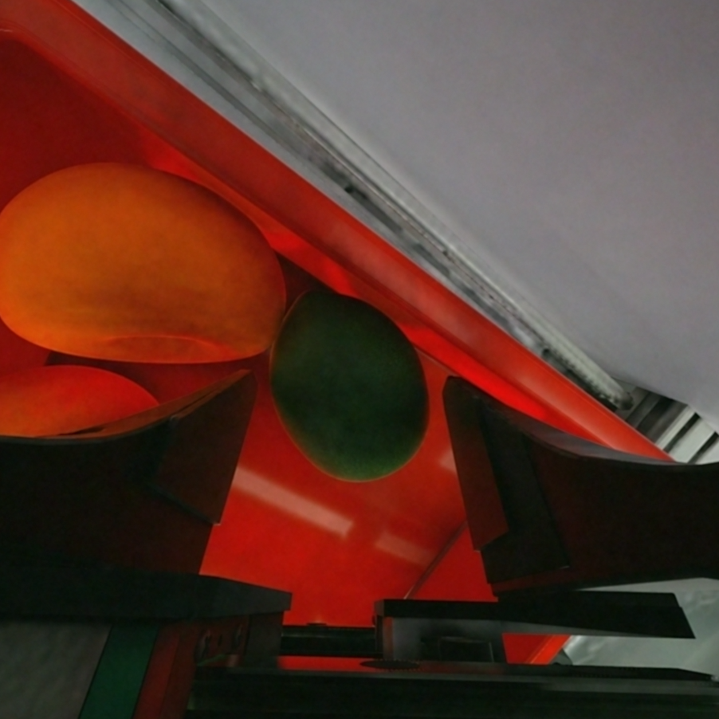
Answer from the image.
The dark green fruit at pixel (325,397) sits 4.6 in from the camera.
Relative to the camera, the orange fruit at pixel (52,243) sits at a depth of 3.1 in.
The nearer to the camera, of point (469,474) and point (27,691), is point (27,691).
Point (401,560) appears at a camera distance of 8.8 in.
